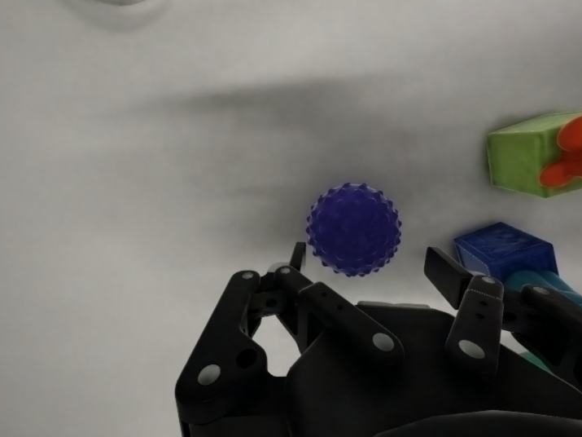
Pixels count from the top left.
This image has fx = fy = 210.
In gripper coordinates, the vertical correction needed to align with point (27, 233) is 1.2 inches down.
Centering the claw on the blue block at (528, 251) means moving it 5.9 inches right and 0.5 inches down.
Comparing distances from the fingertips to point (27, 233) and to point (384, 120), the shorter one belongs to point (384, 120).
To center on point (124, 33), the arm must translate left.
